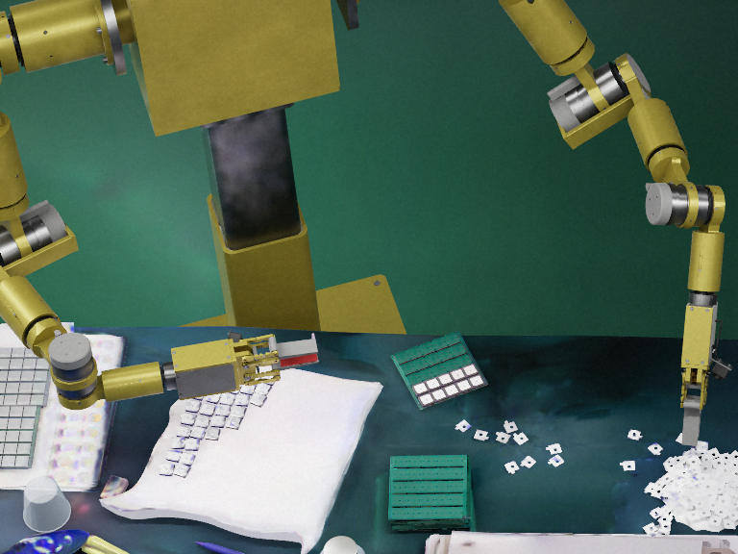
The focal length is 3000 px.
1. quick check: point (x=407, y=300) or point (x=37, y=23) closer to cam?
In the comparison between point (x=407, y=300) and point (x=37, y=23), the closer to the camera is point (x=37, y=23).
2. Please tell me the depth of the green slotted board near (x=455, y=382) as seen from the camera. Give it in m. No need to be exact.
From where the picture was taken, the green slotted board near (x=455, y=382) is about 4.7 meters away.
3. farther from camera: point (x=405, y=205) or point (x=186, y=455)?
Of point (x=405, y=205) and point (x=186, y=455), the more distant from the viewpoint is point (x=405, y=205).
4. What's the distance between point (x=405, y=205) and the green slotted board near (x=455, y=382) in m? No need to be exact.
The green slotted board near (x=455, y=382) lies at a distance from point (x=405, y=205) of about 1.3 meters.
